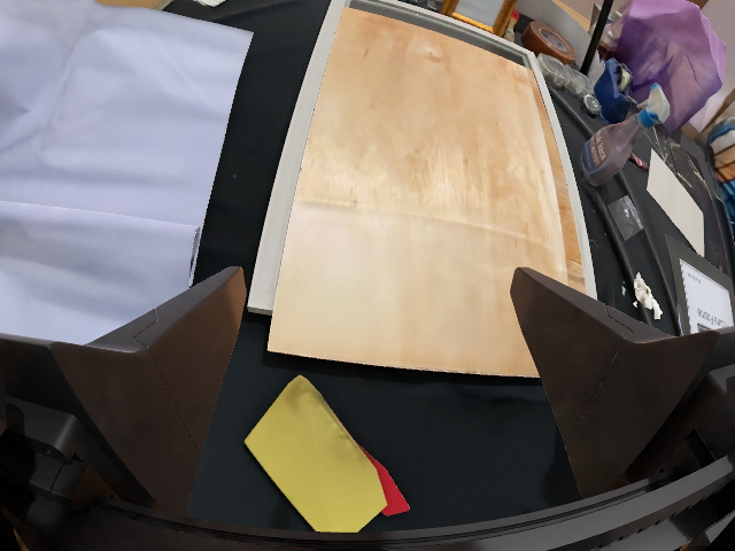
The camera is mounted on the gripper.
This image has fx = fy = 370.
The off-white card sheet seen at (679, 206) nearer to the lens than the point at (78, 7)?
no
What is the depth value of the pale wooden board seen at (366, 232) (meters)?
approx. 0.372 m
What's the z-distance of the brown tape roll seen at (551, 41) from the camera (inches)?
approx. 26.9 in
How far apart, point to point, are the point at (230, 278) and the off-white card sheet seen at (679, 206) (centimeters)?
approx. 97.2 cm
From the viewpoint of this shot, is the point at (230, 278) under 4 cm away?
no
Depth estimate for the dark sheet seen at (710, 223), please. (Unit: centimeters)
approx. 69.3 cm
